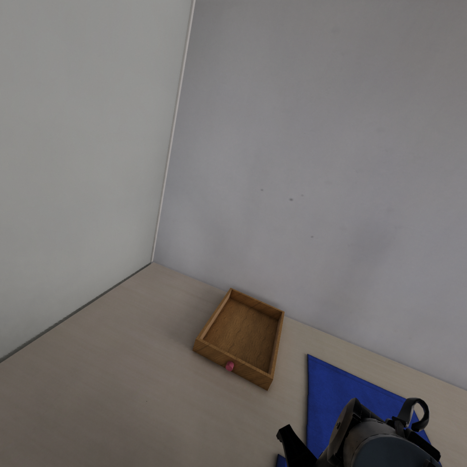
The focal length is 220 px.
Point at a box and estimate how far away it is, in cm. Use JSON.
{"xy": [257, 325], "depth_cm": 72.5}
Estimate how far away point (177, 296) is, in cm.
76.1
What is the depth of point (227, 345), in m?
0.620
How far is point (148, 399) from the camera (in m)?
0.448
